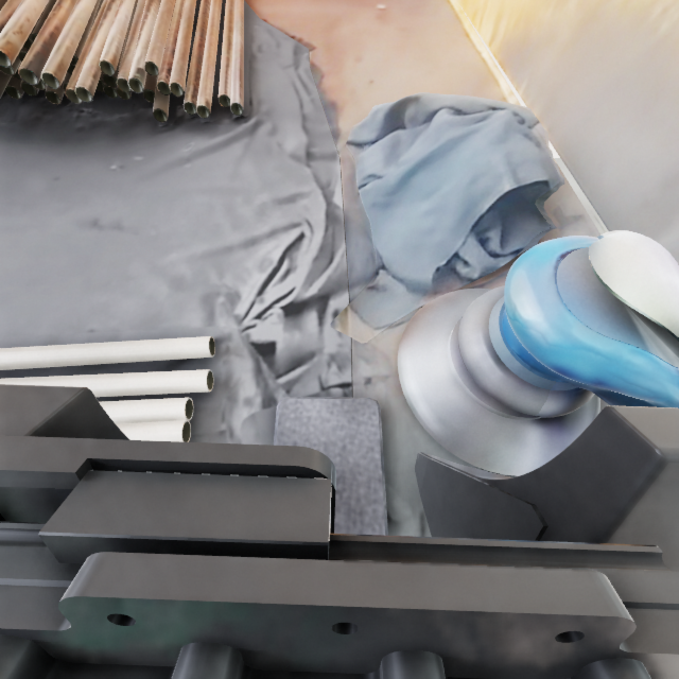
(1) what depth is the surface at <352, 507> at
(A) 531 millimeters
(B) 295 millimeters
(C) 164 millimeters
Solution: C
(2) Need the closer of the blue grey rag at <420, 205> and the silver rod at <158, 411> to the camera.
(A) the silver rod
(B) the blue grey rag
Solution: A
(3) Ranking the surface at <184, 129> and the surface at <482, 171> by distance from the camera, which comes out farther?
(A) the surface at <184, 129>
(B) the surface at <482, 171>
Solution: A
